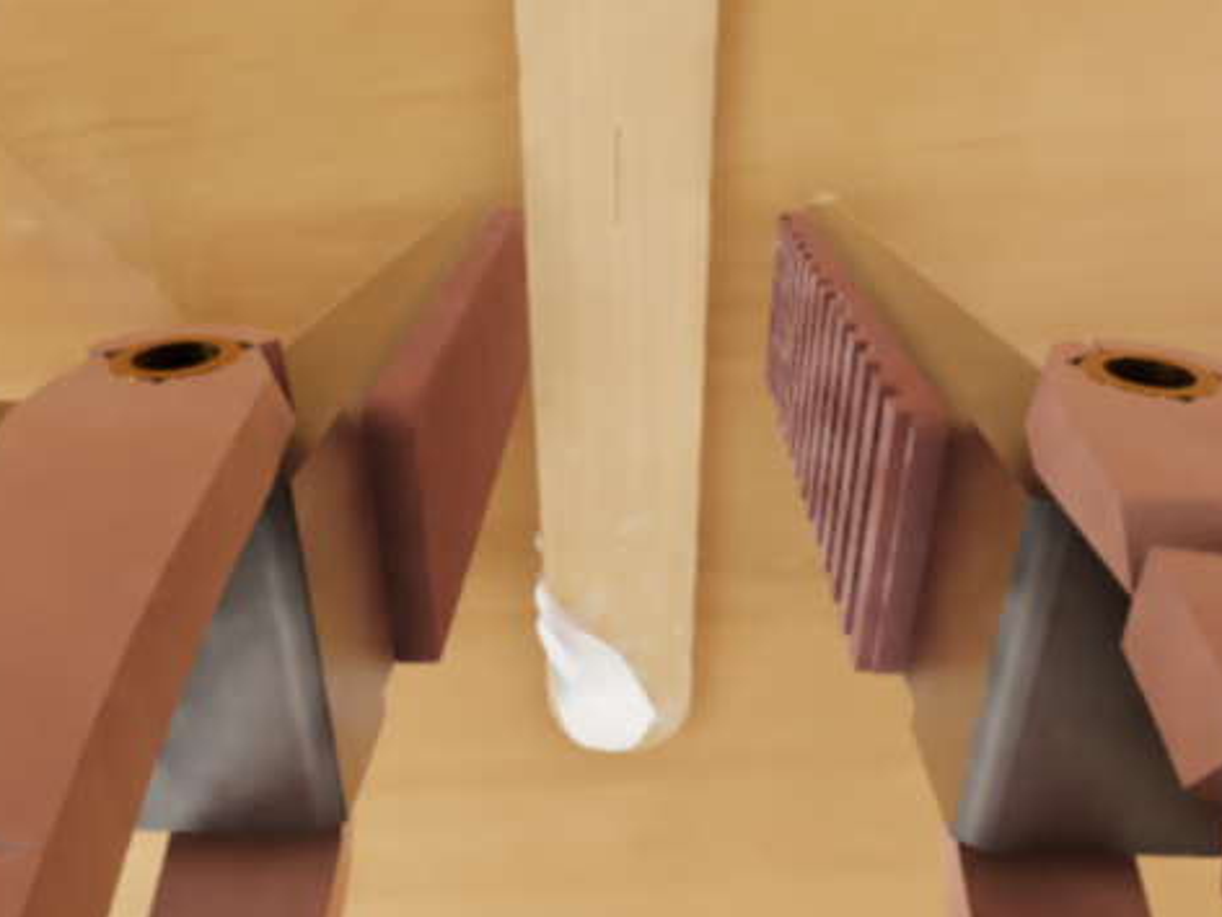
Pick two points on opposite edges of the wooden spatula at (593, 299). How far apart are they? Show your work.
True size ~ 2.6 cm
Endpoints: (531, 299), (706, 299)
Apparent size = 706 - 531 = 175 px
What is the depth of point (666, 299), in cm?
13.7
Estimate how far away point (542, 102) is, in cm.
12.5
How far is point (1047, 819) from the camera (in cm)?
5.1
